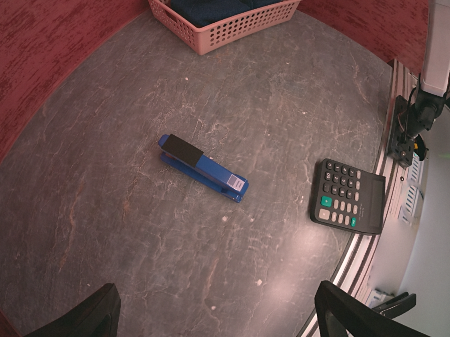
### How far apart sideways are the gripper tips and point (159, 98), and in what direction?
Probably 109 mm to the left.

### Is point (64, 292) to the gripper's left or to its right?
Left for point (64, 292).

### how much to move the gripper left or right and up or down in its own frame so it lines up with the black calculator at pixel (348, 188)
It's 230 mm to the right and 69 mm down.

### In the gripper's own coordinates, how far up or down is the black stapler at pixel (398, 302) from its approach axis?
241 mm down in the tool frame.

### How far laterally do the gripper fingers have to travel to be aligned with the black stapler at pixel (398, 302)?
Should be 325 mm to the right.

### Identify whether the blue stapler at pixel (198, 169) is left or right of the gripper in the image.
Going by the photo, left.

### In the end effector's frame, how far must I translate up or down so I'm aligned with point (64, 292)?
For the arm to point straight at point (64, 292), its up/down shift in the gripper frame is 215 mm down.

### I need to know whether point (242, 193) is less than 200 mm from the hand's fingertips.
nope

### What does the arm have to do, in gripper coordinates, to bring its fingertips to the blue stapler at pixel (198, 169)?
The fingertips will meet the blue stapler at pixel (198, 169) after a gripper-frame move of 25 mm to the left, 28 mm down and 243 mm forward.

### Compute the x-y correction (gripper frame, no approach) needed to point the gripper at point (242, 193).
In the gripper frame, pointing the fingers straight at point (242, 193) calls for a shift of 39 mm to the right and 62 mm down.

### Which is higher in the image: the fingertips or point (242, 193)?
Point (242, 193) is higher in the image.

